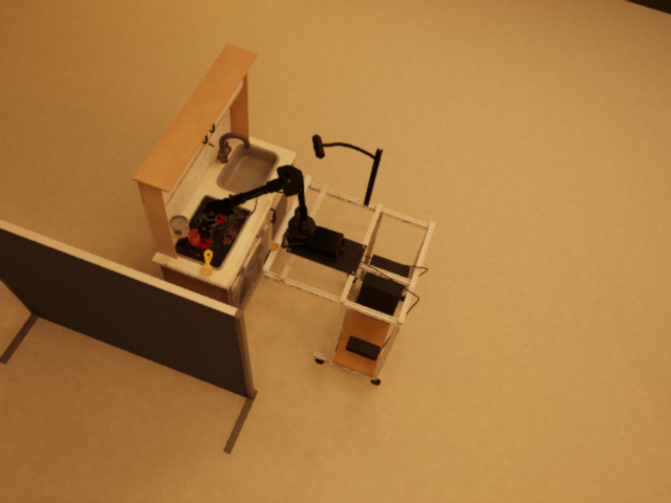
depth to pixel x=319, y=389	2.6m
pixel x=498, y=236 z distance from camera	3.2m
camera-to-pixel x=182, y=417 distance	2.5m
Euclidean distance pixel x=319, y=389 to pixel x=78, y=86	2.2m
